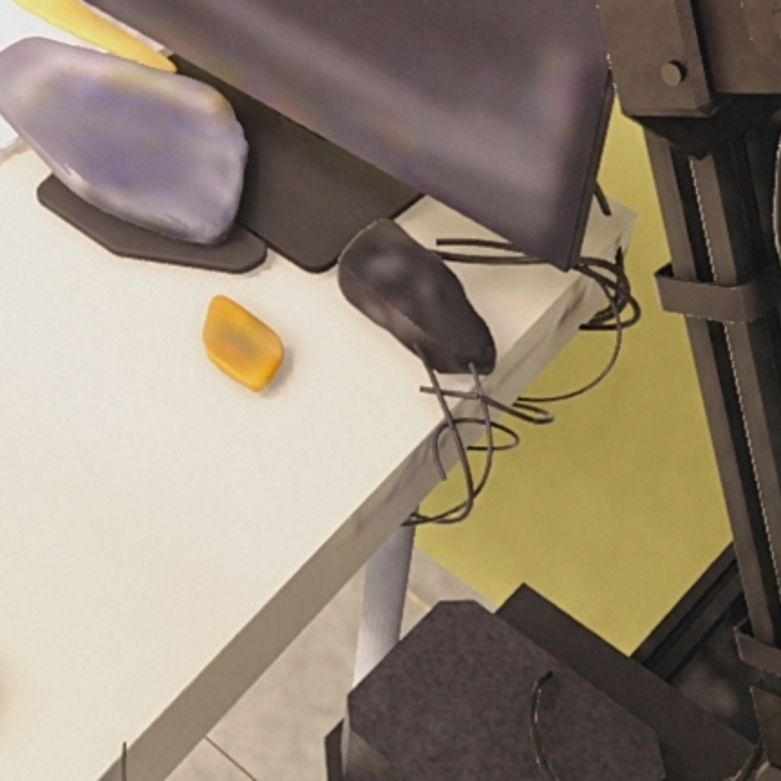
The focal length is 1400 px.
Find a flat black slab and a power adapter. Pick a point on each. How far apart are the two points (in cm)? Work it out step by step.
Flat black slab: pixel (221, 255), depth ≈ 87.2 cm
Power adapter: pixel (414, 297), depth ≈ 82.0 cm
Difference in the image plane ≈ 12.0 cm
Depth difference = 87.2 - 82.0 = 5.2 cm
Total distance = sqrt(difference in the image plane^2 + depth difference^2) = sqrt(12.0^2 + 5.2^2) = 13.1 cm
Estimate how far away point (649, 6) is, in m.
0.278
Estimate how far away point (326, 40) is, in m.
0.819
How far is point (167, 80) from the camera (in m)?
0.951
